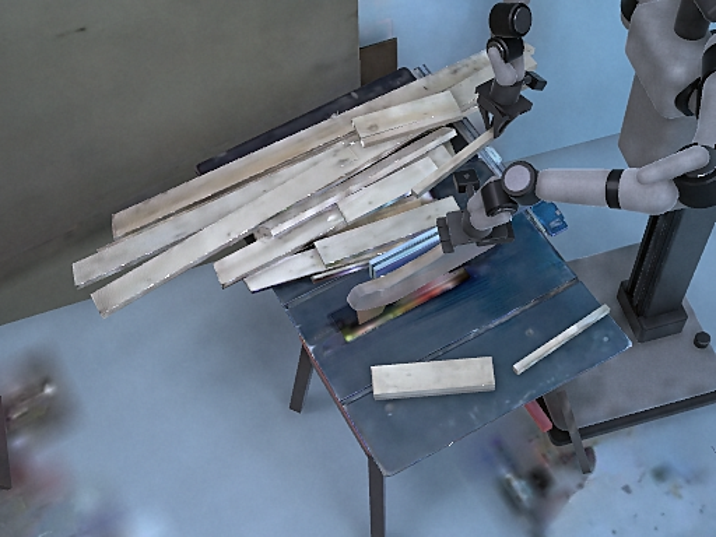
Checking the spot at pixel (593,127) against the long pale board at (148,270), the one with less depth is the long pale board at (148,270).
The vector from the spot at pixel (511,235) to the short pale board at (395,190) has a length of 0.5 metres.
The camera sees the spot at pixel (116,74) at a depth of 2.4 metres.
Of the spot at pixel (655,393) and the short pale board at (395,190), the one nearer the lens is the short pale board at (395,190).
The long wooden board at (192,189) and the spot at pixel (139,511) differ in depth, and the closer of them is the long wooden board at (192,189).
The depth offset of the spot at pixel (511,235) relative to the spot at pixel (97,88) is -0.6 metres.
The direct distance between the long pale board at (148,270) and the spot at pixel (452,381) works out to 0.7 metres.
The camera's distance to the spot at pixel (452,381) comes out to 2.1 metres.
